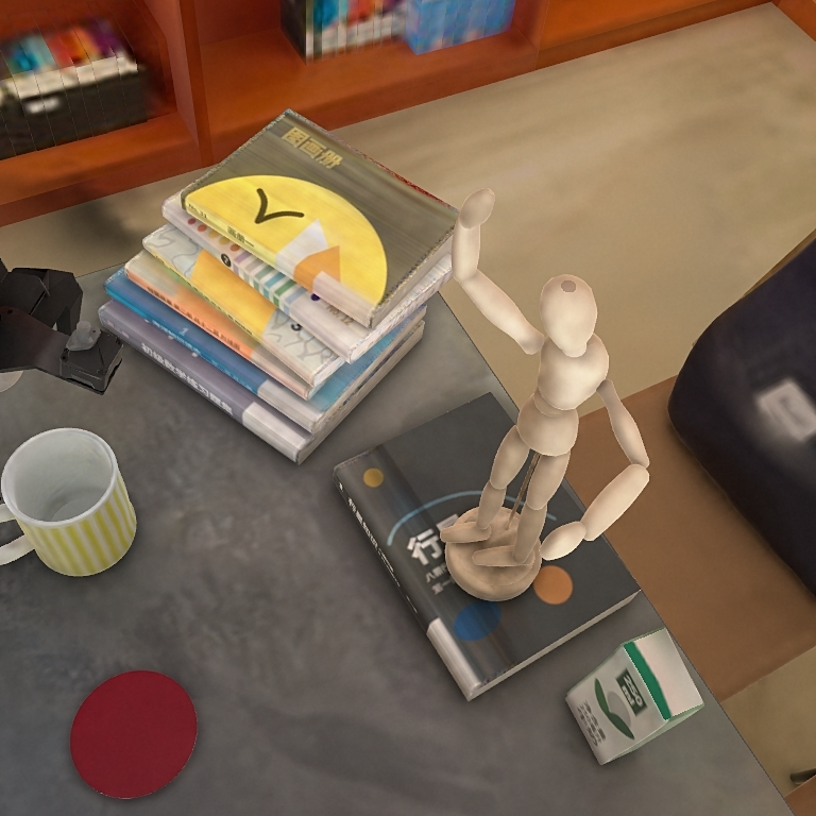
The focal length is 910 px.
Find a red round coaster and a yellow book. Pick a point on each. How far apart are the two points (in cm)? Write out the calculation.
Red round coaster: pixel (135, 734), depth ~ 65.0 cm
Yellow book: pixel (262, 317), depth ~ 77.1 cm
Offset in the image plane ~ 31.7 cm
Depth offset = 77.1 - 65.0 = 12.1 cm
Total distance = sqrt(offset in the image plane**2 + depth offset**2) = sqrt(31.7**2 + 12.1**2) = 33.9 cm
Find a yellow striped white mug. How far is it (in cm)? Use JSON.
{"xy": [85, 521], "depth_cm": 64.0}
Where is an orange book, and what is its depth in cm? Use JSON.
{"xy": [217, 325], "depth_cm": 78.2}
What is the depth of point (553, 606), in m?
0.705
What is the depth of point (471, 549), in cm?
70.5
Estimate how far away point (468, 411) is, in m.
0.794
